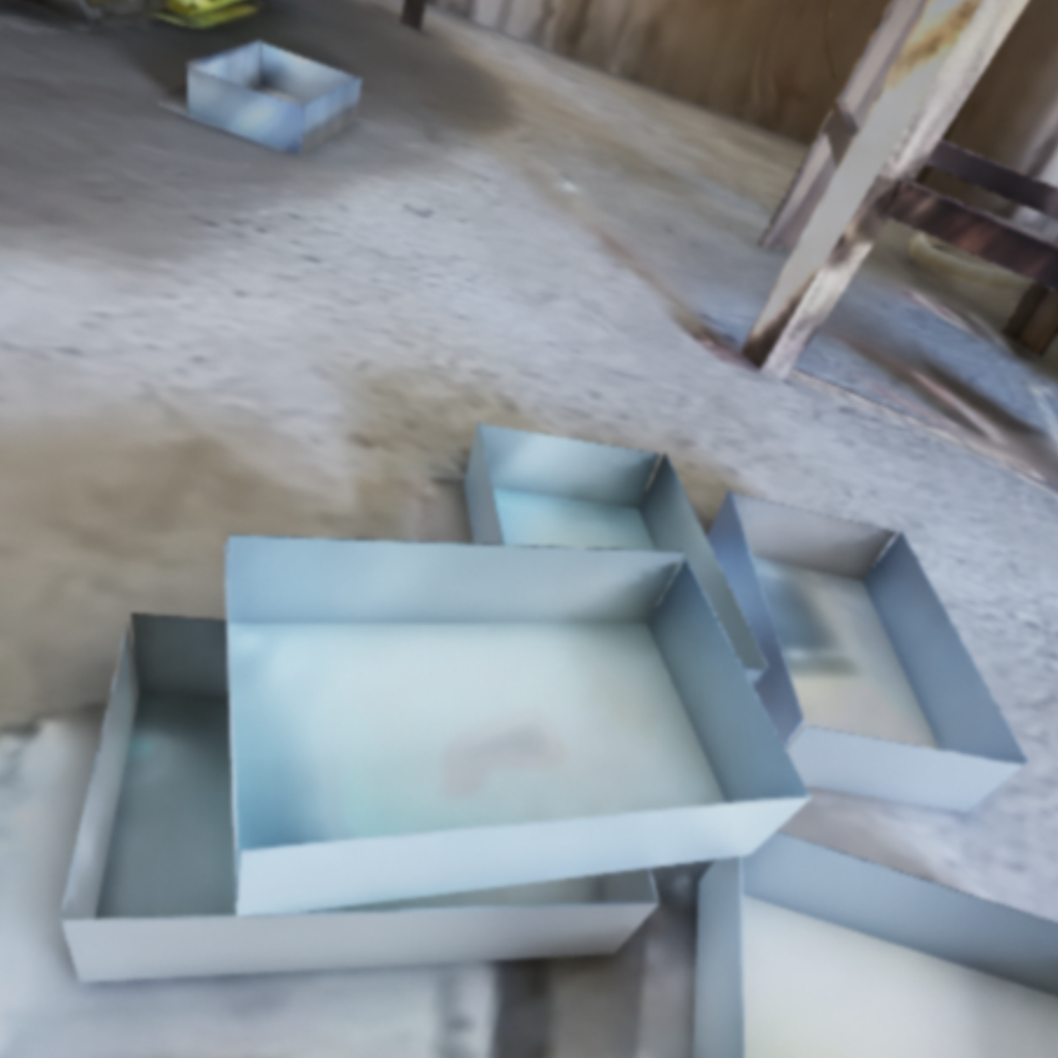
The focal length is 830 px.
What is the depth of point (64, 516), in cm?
40.8
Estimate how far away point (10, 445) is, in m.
0.433
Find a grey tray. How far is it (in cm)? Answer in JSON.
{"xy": [282, 85], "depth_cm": 98.7}
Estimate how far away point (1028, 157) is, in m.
1.720
